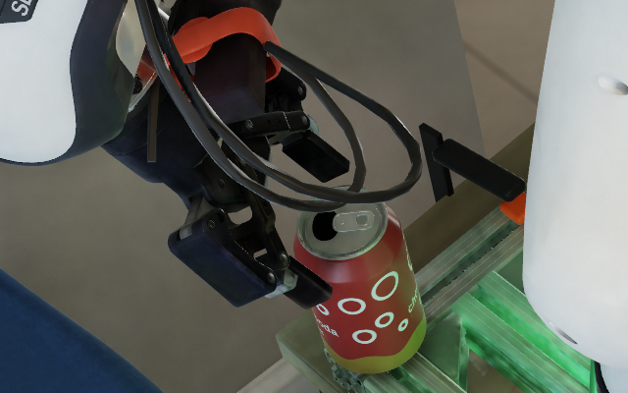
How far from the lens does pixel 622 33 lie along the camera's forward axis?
2.523 ft

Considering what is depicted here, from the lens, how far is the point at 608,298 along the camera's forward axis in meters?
0.79

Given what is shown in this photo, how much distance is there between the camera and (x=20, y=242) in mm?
1847

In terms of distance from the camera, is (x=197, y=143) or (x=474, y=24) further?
(x=474, y=24)

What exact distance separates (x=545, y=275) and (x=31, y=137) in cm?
24.3

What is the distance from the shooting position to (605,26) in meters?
0.77

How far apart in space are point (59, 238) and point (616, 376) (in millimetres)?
967

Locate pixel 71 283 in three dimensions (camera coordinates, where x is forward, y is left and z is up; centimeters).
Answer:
(192.2, 22.8, -8.1)

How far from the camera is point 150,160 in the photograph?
1.04m

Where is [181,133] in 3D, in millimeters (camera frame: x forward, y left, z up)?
(1071, 69, 33)

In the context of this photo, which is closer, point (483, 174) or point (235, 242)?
point (235, 242)

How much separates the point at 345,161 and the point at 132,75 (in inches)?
11.37

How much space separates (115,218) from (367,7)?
317 millimetres

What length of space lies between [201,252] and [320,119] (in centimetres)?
94.7

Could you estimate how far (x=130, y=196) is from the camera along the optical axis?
190.6 cm

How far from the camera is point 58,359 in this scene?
123.1 centimetres

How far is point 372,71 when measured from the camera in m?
2.03

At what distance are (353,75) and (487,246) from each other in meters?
0.73

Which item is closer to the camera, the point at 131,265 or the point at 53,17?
the point at 53,17

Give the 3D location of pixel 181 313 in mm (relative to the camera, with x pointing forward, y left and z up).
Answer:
(2052, 133, -117)

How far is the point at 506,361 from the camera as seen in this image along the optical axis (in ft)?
4.10

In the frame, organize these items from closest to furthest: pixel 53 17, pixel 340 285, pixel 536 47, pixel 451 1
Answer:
pixel 53 17 → pixel 340 285 → pixel 451 1 → pixel 536 47

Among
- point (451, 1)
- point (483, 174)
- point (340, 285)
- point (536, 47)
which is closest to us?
point (340, 285)
